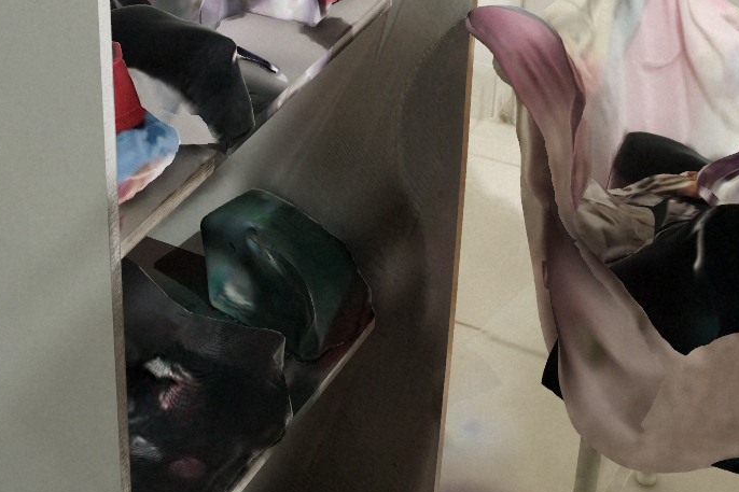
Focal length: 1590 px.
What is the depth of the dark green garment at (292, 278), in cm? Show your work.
Actual span: about 21.8 cm
Edges: (200, 223), (367, 324)
Span in pixels = sqrt((367 - 200)^2 + (324 - 223)^2) = 195 px
Distance from the camera = focal length * actual span / span in pixels = 1590 * 21.8 / 195 = 177.8 cm
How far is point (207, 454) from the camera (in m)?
1.56
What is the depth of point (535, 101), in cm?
144.8
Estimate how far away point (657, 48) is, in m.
1.87
